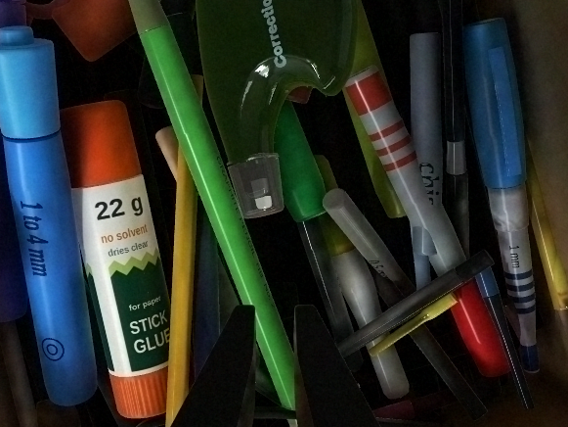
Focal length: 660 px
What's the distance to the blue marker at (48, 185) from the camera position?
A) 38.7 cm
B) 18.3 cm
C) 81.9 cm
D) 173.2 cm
B
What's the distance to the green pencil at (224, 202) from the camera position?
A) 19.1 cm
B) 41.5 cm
A
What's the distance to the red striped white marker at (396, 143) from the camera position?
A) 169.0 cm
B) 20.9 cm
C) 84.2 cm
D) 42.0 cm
B
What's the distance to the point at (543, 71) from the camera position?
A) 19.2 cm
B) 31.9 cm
A
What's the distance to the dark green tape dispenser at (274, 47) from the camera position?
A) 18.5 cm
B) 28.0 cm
A
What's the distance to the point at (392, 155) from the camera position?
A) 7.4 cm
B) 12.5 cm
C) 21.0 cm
C
